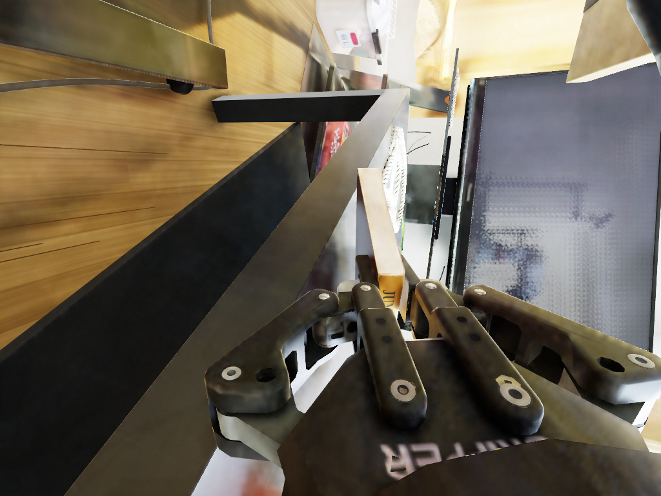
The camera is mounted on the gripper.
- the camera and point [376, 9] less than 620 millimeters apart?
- no
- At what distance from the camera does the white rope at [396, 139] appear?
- 439 millimeters
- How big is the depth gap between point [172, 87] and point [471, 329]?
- 488 millimeters
